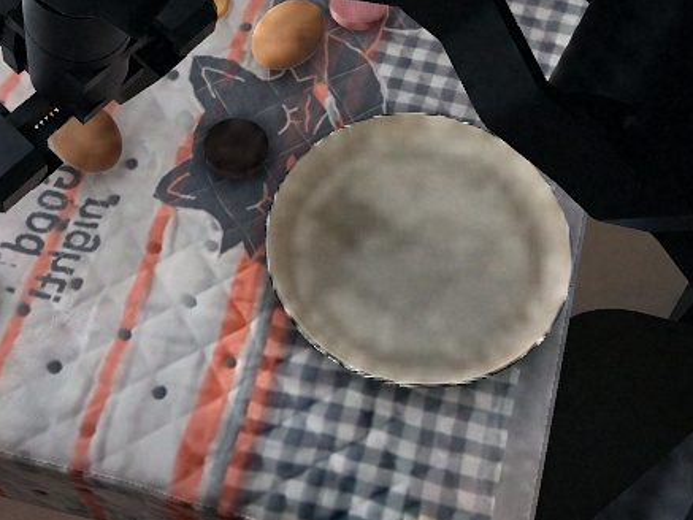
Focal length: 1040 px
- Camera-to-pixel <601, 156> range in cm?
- Close to 36.2 cm.
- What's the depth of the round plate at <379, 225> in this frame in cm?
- 69.2 cm, roughly.
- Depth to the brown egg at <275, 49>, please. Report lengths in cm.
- That's 71.7 cm.
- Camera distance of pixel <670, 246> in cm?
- It's 42.5 cm away.
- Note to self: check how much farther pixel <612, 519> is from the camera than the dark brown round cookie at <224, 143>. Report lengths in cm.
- Something like 18.3 cm.
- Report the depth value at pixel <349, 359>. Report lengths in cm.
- It's roughly 63.9 cm from the lens.
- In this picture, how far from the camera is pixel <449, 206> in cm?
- That's 70.2 cm.
